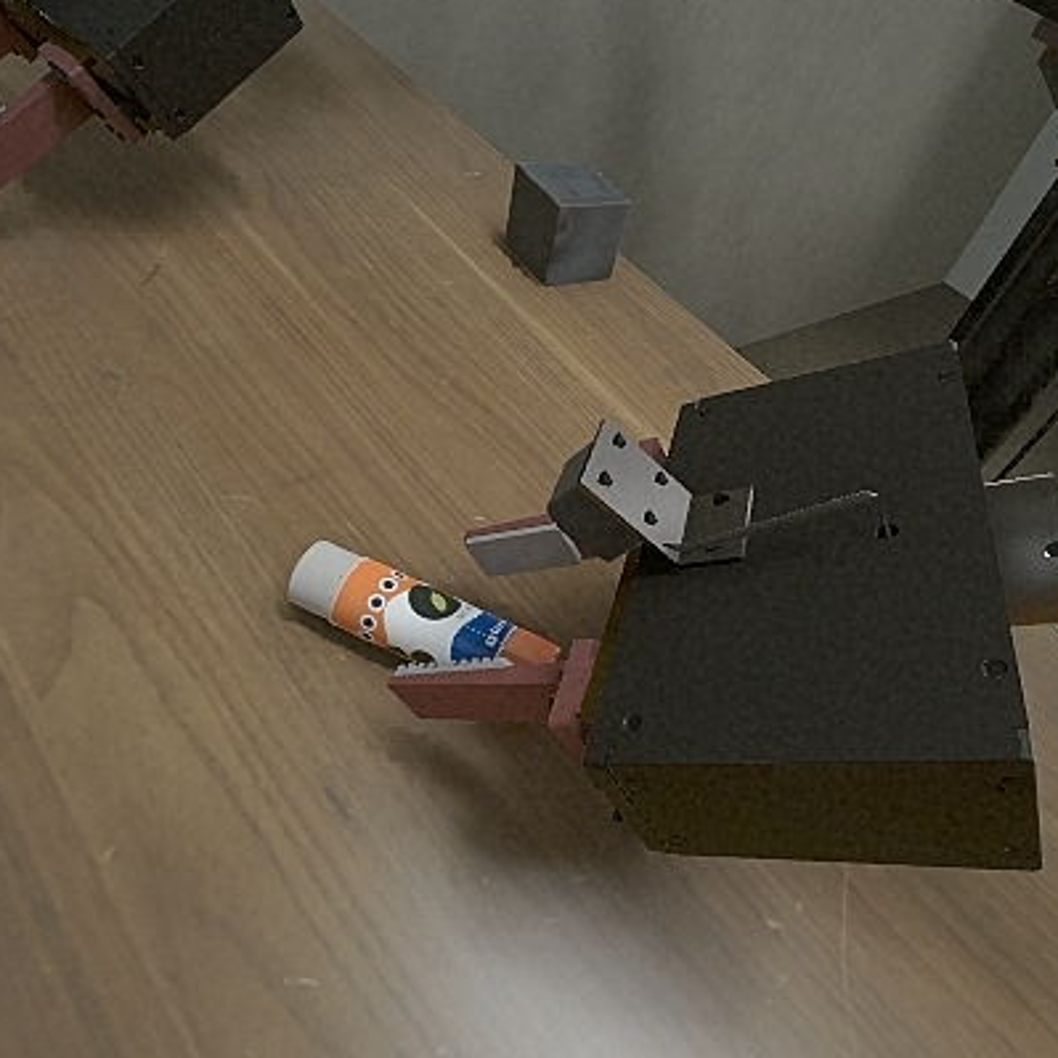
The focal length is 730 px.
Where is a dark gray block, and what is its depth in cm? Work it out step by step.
Position in the image: (566, 237)
Edge pixels: (558, 286), (576, 162)
Apparent size = sqrt((576 - 558)^2 + (286 - 162)^2) = 125 px
Actual size ≈ 7.7 cm
Distance from the camera = focal length * actual size / apparent size = 730 * 7.7 / 125 = 45.0 cm
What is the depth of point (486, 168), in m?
0.540
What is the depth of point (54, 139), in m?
0.338
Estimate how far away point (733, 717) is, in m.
0.151
